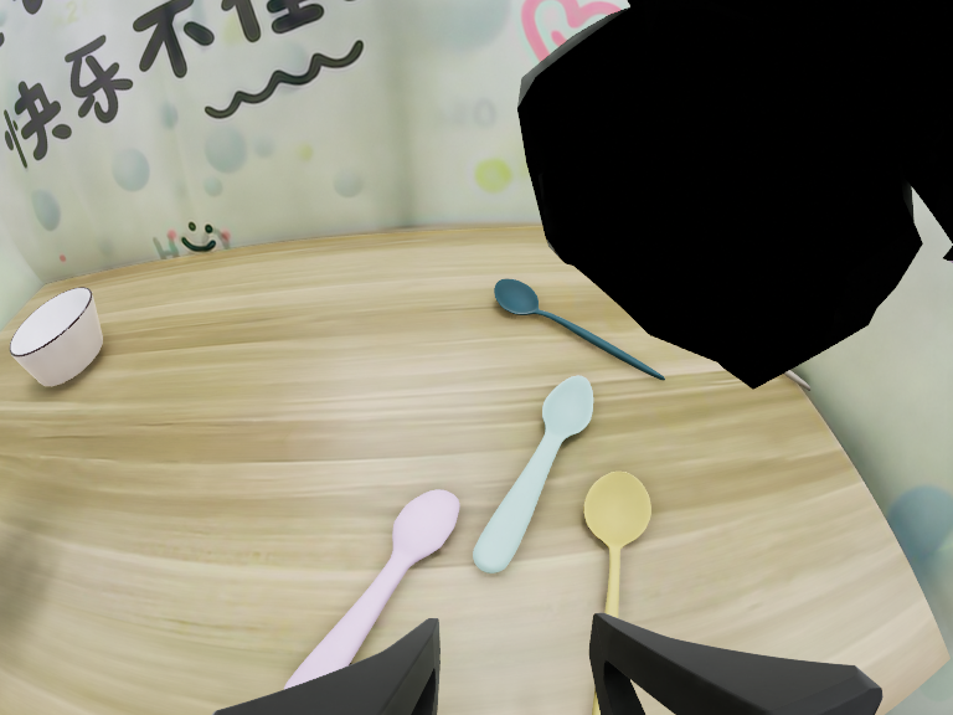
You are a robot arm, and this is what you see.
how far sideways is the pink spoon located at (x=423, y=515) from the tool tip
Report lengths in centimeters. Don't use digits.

left: four centimetres

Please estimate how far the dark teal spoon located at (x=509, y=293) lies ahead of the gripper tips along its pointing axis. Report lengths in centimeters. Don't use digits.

thirty-two centimetres

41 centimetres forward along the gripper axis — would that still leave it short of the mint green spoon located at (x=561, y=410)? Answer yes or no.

no

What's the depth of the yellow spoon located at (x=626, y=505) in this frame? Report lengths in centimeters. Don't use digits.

twenty-five centimetres

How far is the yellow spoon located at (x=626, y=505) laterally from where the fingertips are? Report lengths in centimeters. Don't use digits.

right: eight centimetres

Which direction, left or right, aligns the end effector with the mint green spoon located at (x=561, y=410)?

right

